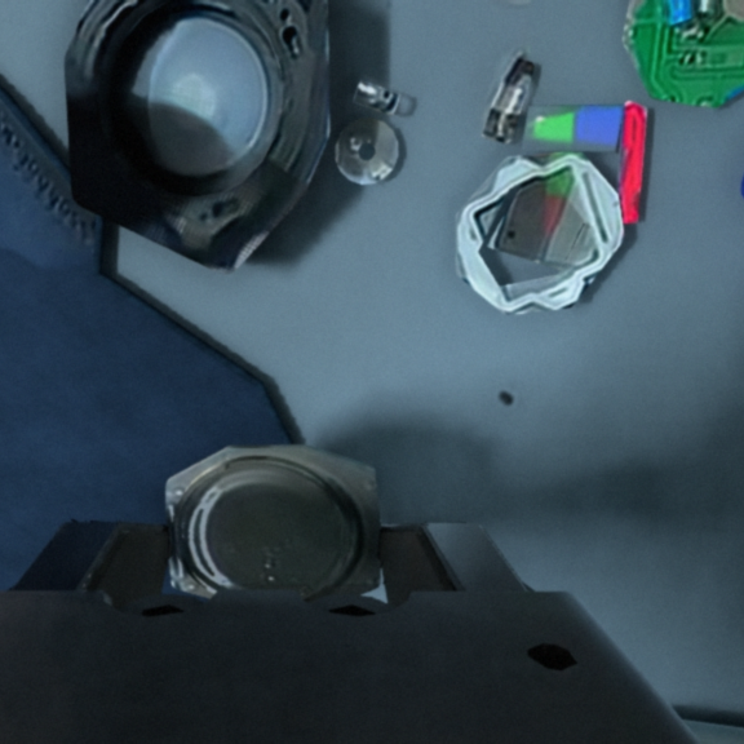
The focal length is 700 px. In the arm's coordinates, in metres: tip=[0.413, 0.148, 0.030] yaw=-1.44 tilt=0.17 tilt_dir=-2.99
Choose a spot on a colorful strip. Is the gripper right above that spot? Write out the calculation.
Colorful strip: at (552, 129)
Where the gripper would land: (274, 474)
Offset right in the picture ≈ 0.047 m
Offset up in the picture ≈ 0.064 m
Picture right, in the arm's axes = (cos(yaw), sin(yaw)) = (cos(-1.44), sin(-1.44)) = (0.130, -0.991)
Picture up, in the arm's axes = (-sin(yaw), cos(yaw)) = (0.991, 0.130)
Move = offset right × picture right + offset up × picture up = 0.047 × (0.130, -0.991) + 0.064 × (0.991, 0.130) = (0.070, -0.038) m
New position = tip + move = (0.413, 0.148) + (0.070, -0.038) = (0.483, 0.110) m
Length of the move = √(0.070² + (-0.038)²) = 0.080 m
Lined up (within 0.02 m)? 0.080 ≥ 0.02, so no
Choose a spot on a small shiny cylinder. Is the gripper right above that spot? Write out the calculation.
Small shiny cylinder: at (382, 100)
Where the gripper would land: (274, 474)
Offset right in the picture ≈ 0.017 m
Offset up in the picture ≈ 0.069 m
Picture right, in the arm's axes = (cos(yaw), sin(yaw)) = (cos(-1.44), sin(-1.44)) = (0.130, -0.991)
Picture up, in the arm's axes = (-sin(yaw), cos(yaw)) = (0.991, 0.130)
Move = offset right × picture right + offset up × picture up = 0.017 × (0.130, -0.991) + 0.069 × (0.991, 0.130) = (0.071, -0.008) m
New position = tip + move = (0.413, 0.148) + (0.071, -0.008) = (0.484, 0.140) m
Length of the move = √(0.071² + (-0.008)²) = 0.071 m
Lined up (within 0.02 m)? 0.071 ≥ 0.02, so no
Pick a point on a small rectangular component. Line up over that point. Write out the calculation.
Small rectangular component: at (510, 101)
Where the gripper would land: (274, 474)
Offset right in the picture ≈ 0.039 m
Offset up in the picture ≈ 0.068 m
Picture right, in the arm's axes = (cos(yaw), sin(yaw)) = (cos(-1.44), sin(-1.44)) = (0.130, -0.991)
Picture up, in the arm's axes = (-sin(yaw), cos(yaw)) = (0.991, 0.130)
Move = offset right × picture right + offset up × picture up = 0.039 × (0.130, -0.991) + 0.068 × (0.991, 0.130) = (0.072, -0.030) m
New position = tip + move = (0.413, 0.148) + (0.072, -0.030) = (0.485, 0.118) m
Length of the move = √(0.072² + (-0.030)²) = 0.078 m
Lined up before moving (within 0.02 m)? 0.078 ≥ 0.02, so no
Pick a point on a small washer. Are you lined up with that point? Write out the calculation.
Small washer: at (385, 160)
Where the gripper would land: (274, 474)
Offset right in the picture ≈ 0.019 m
Offset up in the picture ≈ 0.059 m
Picture right, in the arm's axes = (cos(yaw), sin(yaw)) = (cos(-1.44), sin(-1.44)) = (0.130, -0.991)
Picture up, in the arm's axes = (-sin(yaw), cos(yaw)) = (0.991, 0.130)
Move = offset right × picture right + offset up × picture up = 0.019 × (0.130, -0.991) + 0.059 × (0.991, 0.130) = (0.061, -0.011) m
New position = tip + move = (0.413, 0.148) + (0.061, -0.011) = (0.474, 0.137) m
Length of the move = √(0.061² + (-0.011)²) = 0.062 m
Lined up (within 0.02 m)? 0.062 ≥ 0.02, so no
